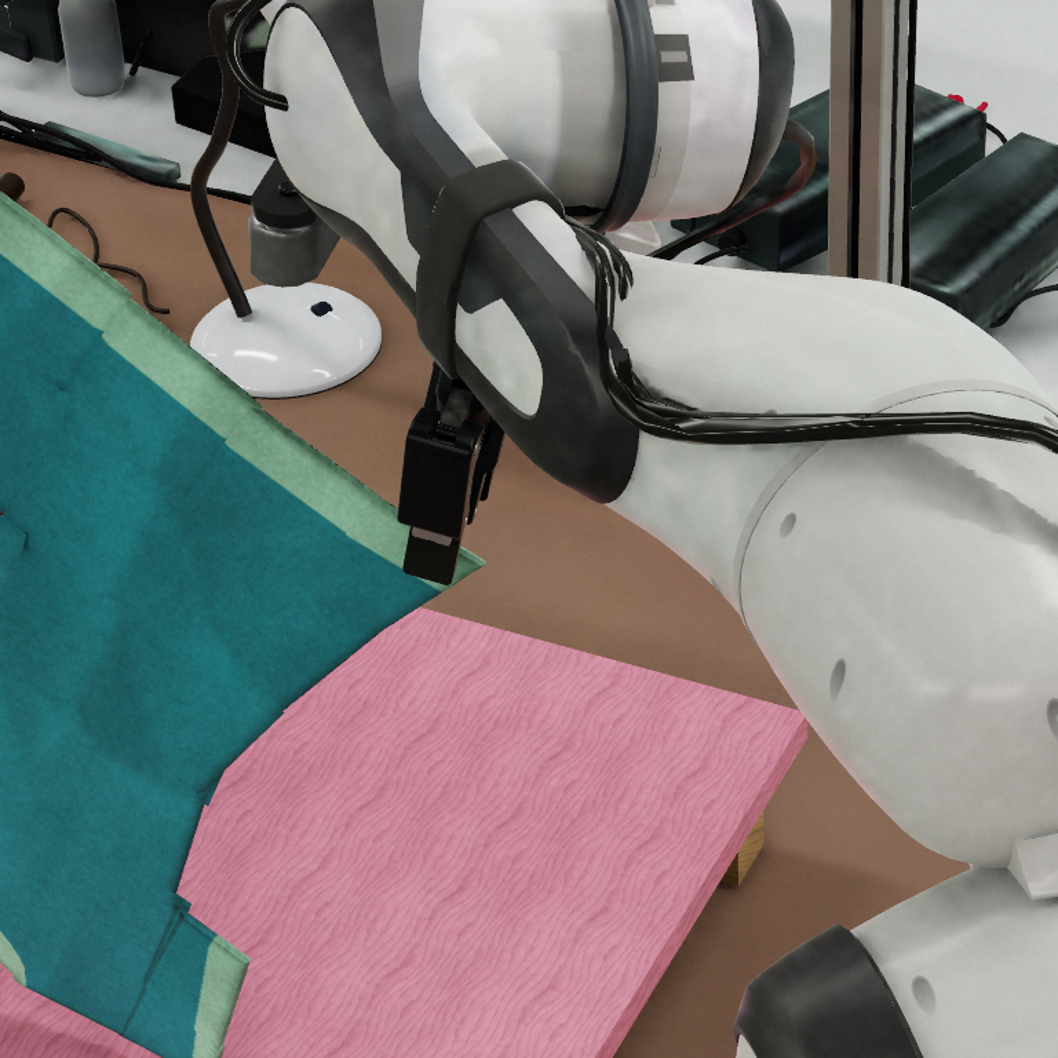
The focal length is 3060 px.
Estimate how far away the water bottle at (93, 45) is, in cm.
262.3
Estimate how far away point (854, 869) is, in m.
1.842
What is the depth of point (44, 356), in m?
1.334
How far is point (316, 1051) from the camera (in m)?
1.611
